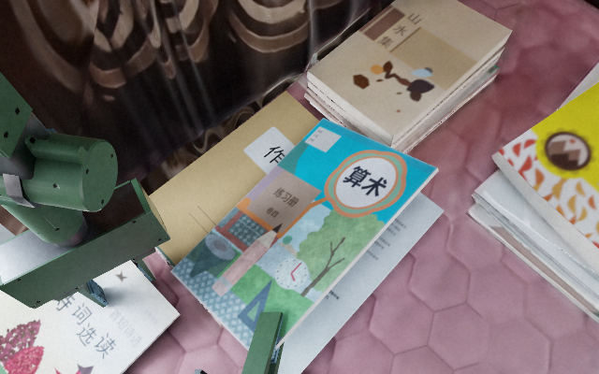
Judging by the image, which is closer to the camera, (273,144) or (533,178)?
(533,178)

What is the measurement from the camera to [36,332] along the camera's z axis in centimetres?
69.8

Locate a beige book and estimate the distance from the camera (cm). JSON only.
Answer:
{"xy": [453, 93], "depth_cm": 74.2}

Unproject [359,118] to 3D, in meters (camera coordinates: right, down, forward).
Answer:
(0.073, -0.083, 0.722)

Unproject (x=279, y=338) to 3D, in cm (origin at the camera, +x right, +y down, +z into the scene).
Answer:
(-1.9, 14.4, 56.8)

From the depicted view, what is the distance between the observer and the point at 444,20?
0.764 metres

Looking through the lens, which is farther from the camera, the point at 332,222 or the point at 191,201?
the point at 191,201

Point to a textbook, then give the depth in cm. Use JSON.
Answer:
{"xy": [366, 204], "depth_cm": 62.9}

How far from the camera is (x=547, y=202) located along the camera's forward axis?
0.685 metres

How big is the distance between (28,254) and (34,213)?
91mm

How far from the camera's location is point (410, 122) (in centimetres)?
70.0

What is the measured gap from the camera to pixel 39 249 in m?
0.559

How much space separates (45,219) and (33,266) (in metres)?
0.078

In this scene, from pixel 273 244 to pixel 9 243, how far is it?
0.855 ft

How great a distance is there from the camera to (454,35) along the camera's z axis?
2.464 ft

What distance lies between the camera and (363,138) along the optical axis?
695mm

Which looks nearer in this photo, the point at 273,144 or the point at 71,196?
the point at 71,196

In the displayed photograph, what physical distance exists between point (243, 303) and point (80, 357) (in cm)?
21.5

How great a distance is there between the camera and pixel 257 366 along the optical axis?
21.55 inches
